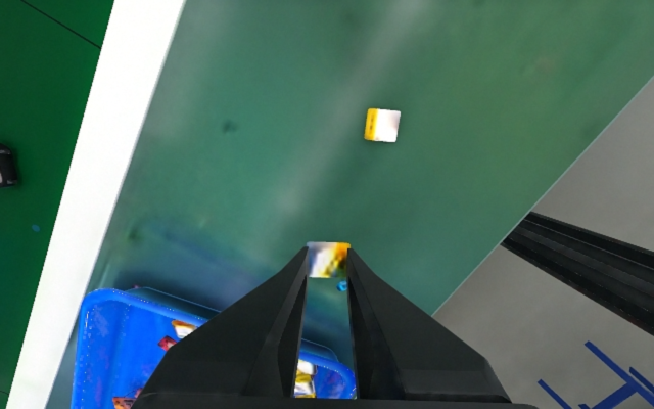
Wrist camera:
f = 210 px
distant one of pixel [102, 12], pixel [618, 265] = pixel [618, 265]
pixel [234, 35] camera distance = 14.6 cm
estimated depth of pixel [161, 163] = 17.0 cm
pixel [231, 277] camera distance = 19.8 cm
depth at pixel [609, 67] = 14.7 cm
